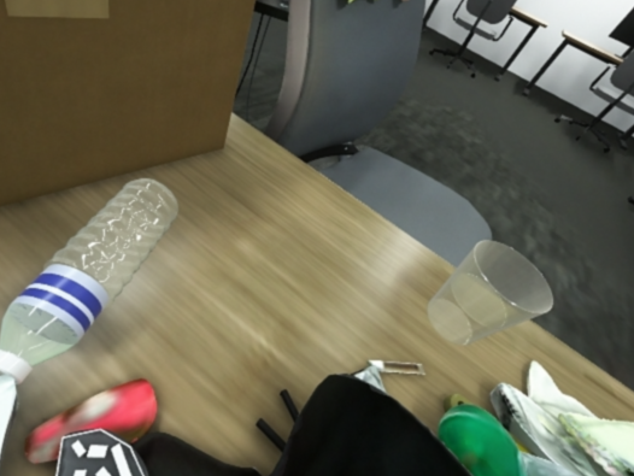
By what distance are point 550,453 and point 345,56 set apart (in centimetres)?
65.6

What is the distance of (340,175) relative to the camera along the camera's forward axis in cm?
91.0

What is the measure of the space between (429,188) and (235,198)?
0.660 m

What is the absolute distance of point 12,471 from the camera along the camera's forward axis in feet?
0.689

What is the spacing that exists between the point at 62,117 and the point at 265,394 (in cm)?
30.9

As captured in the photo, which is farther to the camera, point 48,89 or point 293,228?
point 293,228

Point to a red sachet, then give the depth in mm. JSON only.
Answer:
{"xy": [109, 407], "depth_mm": 243}

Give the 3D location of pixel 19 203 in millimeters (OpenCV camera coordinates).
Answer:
(-296, -35, 322)

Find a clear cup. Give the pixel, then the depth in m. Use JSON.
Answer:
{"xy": [498, 276], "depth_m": 0.417}

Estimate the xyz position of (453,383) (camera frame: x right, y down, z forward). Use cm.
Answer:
(14.5, 15.5, 38.1)

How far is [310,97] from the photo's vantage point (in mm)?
615

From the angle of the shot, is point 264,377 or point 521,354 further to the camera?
point 521,354

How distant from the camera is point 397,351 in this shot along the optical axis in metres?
0.381

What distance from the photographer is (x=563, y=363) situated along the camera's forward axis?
466 mm

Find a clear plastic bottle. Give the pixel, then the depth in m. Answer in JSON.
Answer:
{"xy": [94, 272], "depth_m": 0.252}

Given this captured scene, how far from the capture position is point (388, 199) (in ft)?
2.879

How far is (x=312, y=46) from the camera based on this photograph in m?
0.563

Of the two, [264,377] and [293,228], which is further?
[293,228]

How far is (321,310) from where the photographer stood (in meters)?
0.377

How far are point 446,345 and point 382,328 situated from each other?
8.2 centimetres
